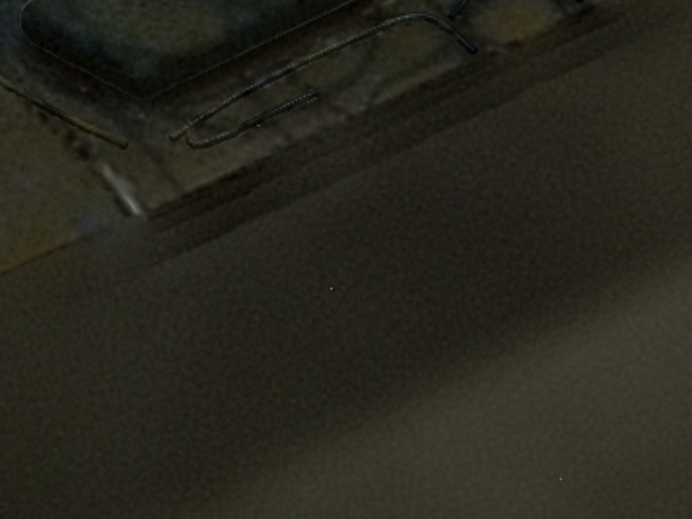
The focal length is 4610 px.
Q1. How far would I have to move to get from the dark elongated wedge @ x=179, y=34 to pixel x=413, y=395 in a straight line?
A1. 0.45m

Q2. Estimate the true distance between pixel x=434, y=288 and pixel x=352, y=477.
A2. 0.23m

Q3. Given 2.2m, is pixel x=413, y=395 nearer the camera than that?
A3. no

Q4. Checking: how far is pixel x=352, y=477 from my camera right now?
A4. 4.13m

